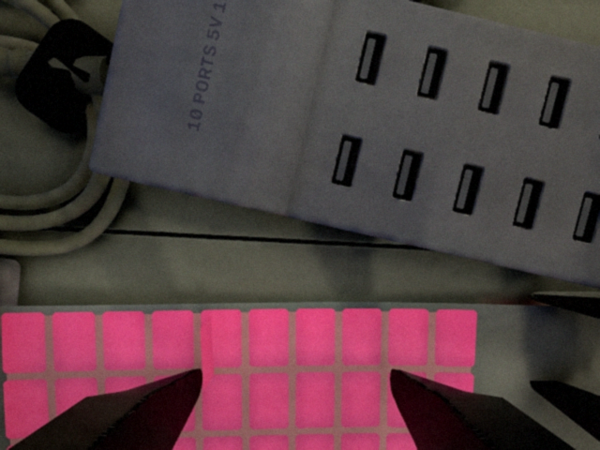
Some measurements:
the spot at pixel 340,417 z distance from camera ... 9.9 cm
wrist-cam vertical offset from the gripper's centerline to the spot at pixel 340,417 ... 1.5 cm down
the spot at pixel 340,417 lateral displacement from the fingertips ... 1.5 cm to the right
